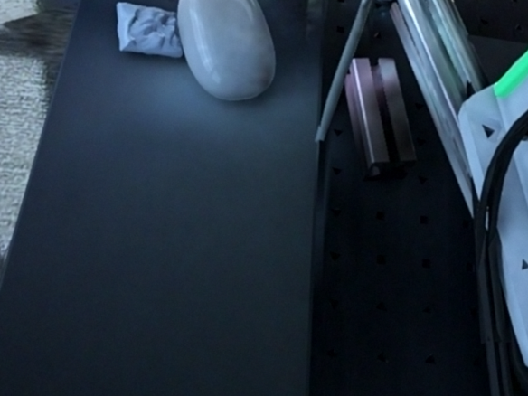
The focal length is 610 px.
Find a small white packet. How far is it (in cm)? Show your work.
Location: (152, 33)
Opposite edges: (117, 26), (179, 33)
Size in the image = sqrt((179 - 117)^2 + (33 - 26)^2) = 62 px
Actual size: about 3.7 cm
Distance = focal length * actual size / size in the image = 610 * 3.7 / 62 = 36.4 cm
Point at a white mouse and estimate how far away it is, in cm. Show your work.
Location: (215, 12)
Opposite edges: (178, 22), (256, 0)
Size in the image = sqrt((256 - 178)^2 + (22 - 0)^2) = 81 px
Actual size: about 4.9 cm
Distance = focal length * actual size / size in the image = 610 * 4.9 / 81 = 36.9 cm
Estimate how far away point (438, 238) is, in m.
0.34
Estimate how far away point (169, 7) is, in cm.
38.9
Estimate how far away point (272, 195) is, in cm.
34.4
